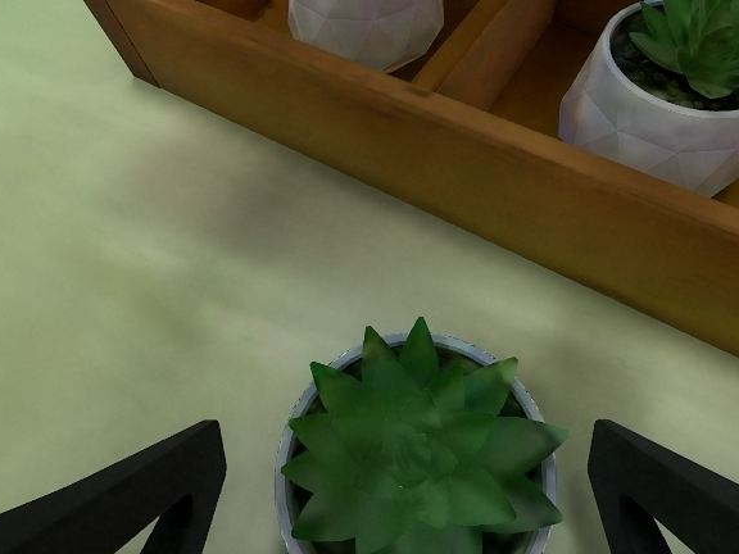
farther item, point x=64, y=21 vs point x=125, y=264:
point x=64, y=21
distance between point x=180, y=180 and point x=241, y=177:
0.024 meters
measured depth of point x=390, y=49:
0.179 meters
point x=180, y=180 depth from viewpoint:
0.187 meters
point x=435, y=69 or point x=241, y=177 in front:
point x=435, y=69
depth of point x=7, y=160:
0.200 meters
